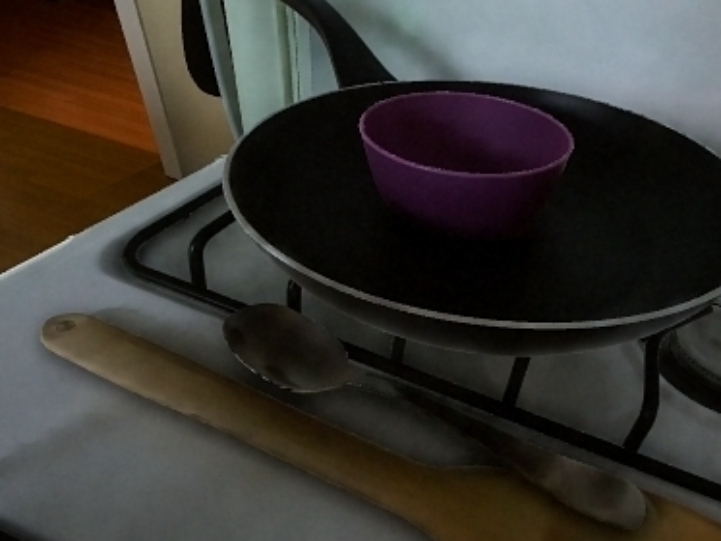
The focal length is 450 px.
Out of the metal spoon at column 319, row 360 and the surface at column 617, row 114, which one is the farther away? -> The surface at column 617, row 114
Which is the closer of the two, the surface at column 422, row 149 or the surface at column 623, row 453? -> The surface at column 623, row 453
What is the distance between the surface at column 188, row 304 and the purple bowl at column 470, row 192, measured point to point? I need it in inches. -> 6.0 inches
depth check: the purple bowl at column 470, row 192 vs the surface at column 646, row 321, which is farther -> The purple bowl at column 470, row 192
